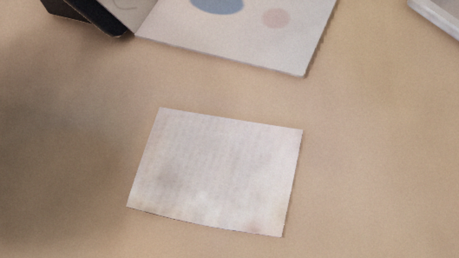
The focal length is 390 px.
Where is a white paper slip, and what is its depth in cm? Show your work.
Pixel: (260, 161)
Opposite edges: (141, 159), (292, 184)
Size in pixels = sqrt((292 - 141)^2 + (184 - 159)^2) = 153 px
Physical size: about 10.9 cm
Distance = focal length * physical size / size in pixels = 390 * 10.9 / 153 = 27.8 cm
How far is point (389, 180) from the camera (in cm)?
26.6
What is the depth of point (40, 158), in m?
0.284
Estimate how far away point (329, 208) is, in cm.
25.9
